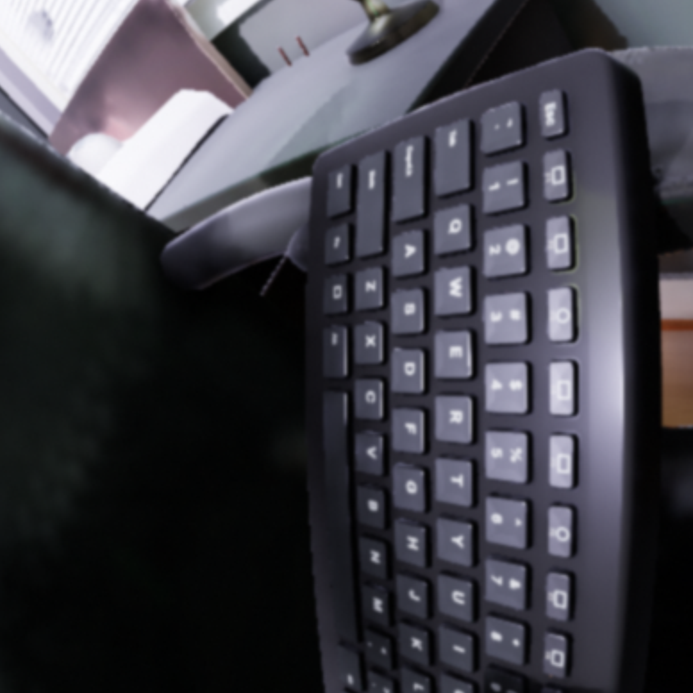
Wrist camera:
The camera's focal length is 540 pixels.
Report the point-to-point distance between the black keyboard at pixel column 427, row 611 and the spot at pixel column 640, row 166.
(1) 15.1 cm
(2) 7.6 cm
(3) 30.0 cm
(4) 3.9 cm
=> 1
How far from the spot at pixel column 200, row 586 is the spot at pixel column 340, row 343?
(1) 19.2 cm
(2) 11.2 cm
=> 1
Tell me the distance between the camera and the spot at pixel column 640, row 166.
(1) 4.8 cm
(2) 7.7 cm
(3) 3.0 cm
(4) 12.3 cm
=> 4
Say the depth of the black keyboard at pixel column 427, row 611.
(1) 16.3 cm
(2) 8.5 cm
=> 1
